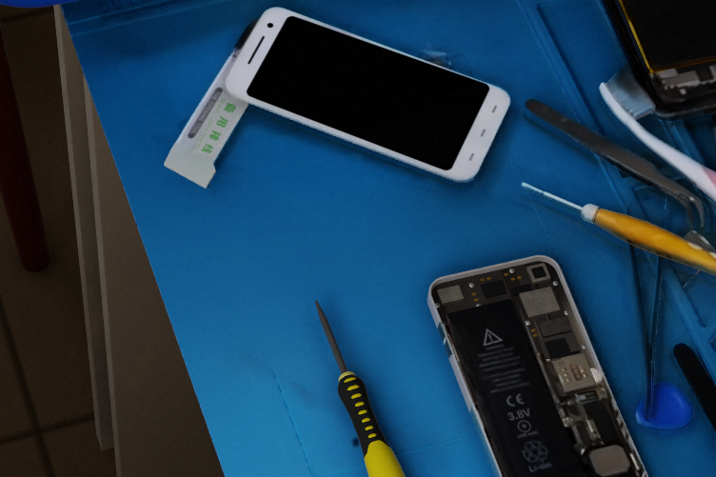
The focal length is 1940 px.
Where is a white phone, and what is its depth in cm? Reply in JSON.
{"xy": [437, 114], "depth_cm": 88.4}
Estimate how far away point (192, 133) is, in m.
0.878
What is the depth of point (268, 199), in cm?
86.5
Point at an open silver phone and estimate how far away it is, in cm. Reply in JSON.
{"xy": [572, 447], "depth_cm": 80.2}
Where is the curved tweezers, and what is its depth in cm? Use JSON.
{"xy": [644, 170], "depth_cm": 86.9}
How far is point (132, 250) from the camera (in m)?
1.272
